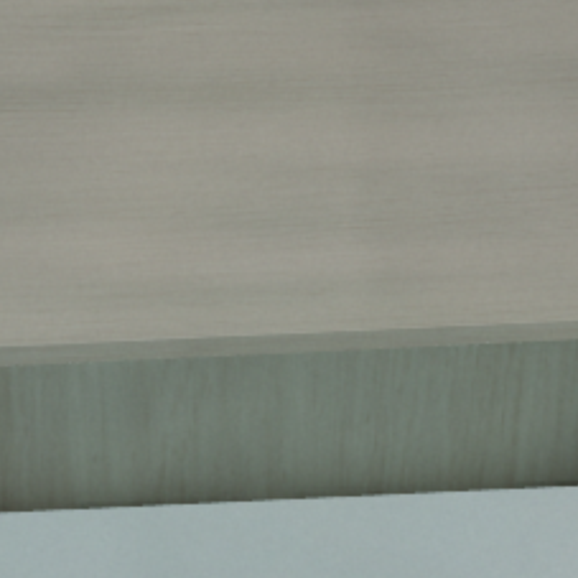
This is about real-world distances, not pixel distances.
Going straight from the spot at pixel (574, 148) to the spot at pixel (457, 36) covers 0.10 m.
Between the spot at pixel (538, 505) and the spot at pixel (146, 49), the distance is 0.34 m.
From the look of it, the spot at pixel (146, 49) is 2.98 m from the camera.
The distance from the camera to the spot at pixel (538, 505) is 2.97 m.
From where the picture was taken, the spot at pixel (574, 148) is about 2.94 m away.
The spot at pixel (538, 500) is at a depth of 2.98 m.
